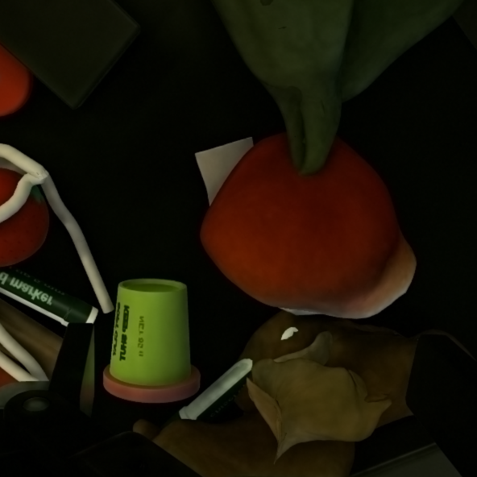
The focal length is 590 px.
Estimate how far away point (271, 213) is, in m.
0.257
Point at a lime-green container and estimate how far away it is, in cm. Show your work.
Position in the image: (138, 313)
Endpoints: (113, 331), (189, 331)
Size in pixels = 189 − 113 = 76 px
Physical size ≈ 3.9 cm
Distance = focal length × physical size / size in pixels = 590 × 3.9 / 76 = 30.3 cm
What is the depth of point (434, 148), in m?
0.303
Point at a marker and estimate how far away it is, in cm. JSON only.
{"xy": [201, 408], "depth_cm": 33.8}
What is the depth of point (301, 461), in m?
0.310
